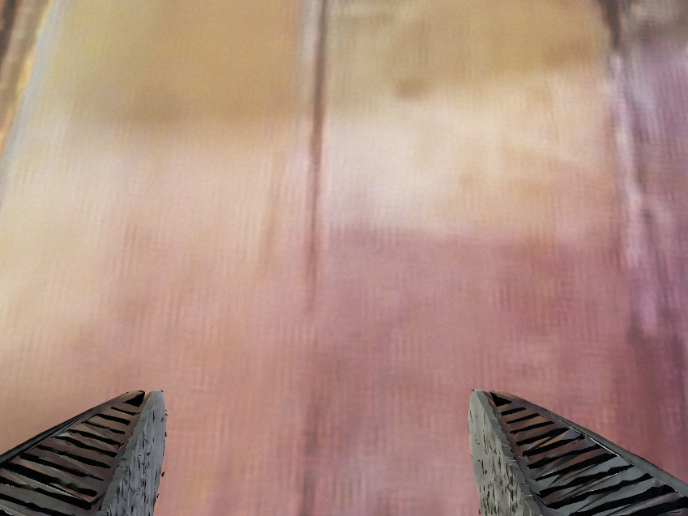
### Find the distance between the point at (549, 447) and the camera.
5.9 inches

### Could you estimate how far the point at (140, 469) is from the camera?
6.0 inches

### camera to the point at (669, 513) distance pls
5.3 inches

### Can you estimate how far the point at (541, 484) is from the point at (549, 447)?
0.5 inches

### Judge whether the point at (541, 484) lies more than 8 inches away from the camera.
no

### Please report the distance between the lens and the point at (514, 515).
5.6 inches

### Estimate the distance from the camera to the point at (530, 434).
6.0 inches

